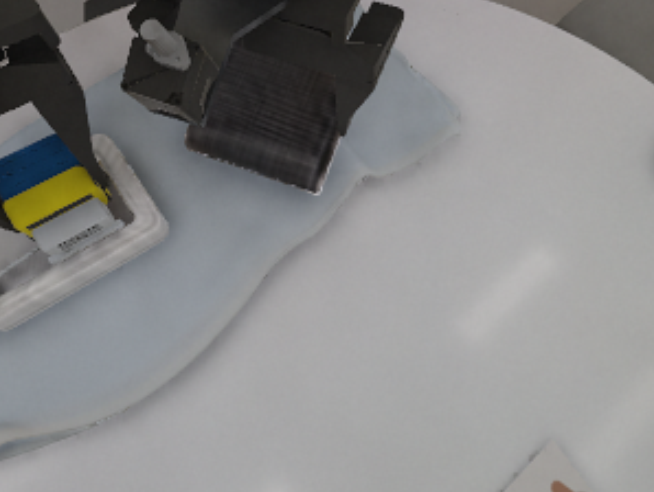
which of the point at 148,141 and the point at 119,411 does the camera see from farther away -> In this photo, of the point at 148,141 and the point at 119,411, the more distant one is the point at 148,141.
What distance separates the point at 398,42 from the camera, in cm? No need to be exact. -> The distance between the lens and the point at 398,42 is 36 centimetres.
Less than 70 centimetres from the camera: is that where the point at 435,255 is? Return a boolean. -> True
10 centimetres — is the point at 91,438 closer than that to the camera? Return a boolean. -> False
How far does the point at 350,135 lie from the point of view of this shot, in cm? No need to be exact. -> From the lens, the point at 350,135 is about 32 centimetres away.
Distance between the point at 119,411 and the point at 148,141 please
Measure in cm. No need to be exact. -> The vector from the point at 119,411 to the point at 148,141 has a length of 17 centimetres.
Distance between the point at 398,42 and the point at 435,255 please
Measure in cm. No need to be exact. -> As the crow flies, the point at 398,42 to the point at 435,255 is 19 centimetres.
